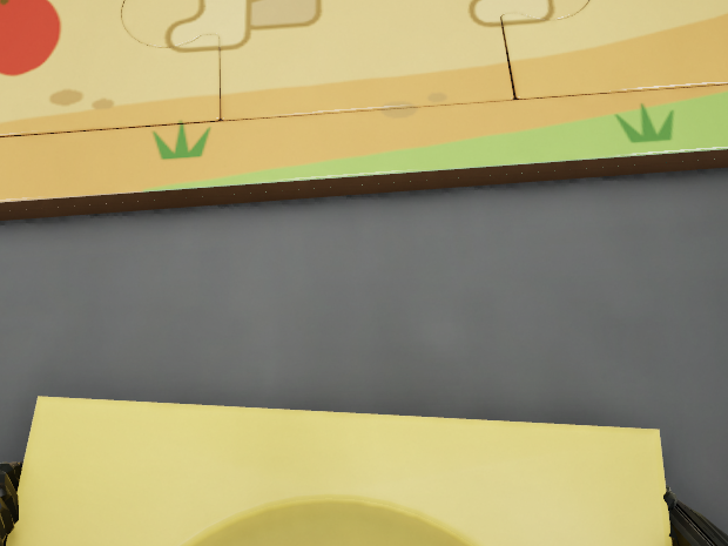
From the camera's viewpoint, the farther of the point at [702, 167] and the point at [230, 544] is the point at [702, 167].
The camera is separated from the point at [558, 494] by 8.7 cm.
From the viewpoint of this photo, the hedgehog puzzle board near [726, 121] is 13.3 cm away.
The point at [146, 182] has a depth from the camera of 13.0 cm.
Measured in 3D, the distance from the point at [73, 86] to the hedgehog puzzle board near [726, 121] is 9.0 cm.
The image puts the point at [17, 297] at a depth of 12.9 cm.
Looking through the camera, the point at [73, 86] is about 13.7 cm away.
